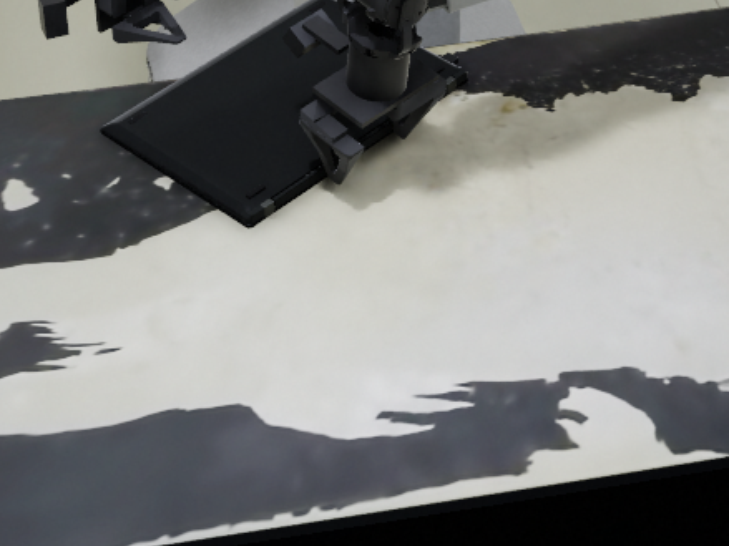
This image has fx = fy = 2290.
Question: the surface at (52, 67) vs the surface at (706, 473), which is further away
Answer: The surface at (52, 67) sits farther back.

Question: What is the distance between the camera and the surface at (168, 185)?
Answer: Depth: 7.1 ft.

Question: camera to the surface at (616, 249) distance pls
Answer: The surface at (616, 249) sits about 6.9 ft away.

Question: Depth of the surface at (494, 296) from the viewer?
Answer: It's about 6.7 ft away.

Question: Looking at this photo, what's the depth of the surface at (196, 442)?
Answer: It's 6.3 ft away.

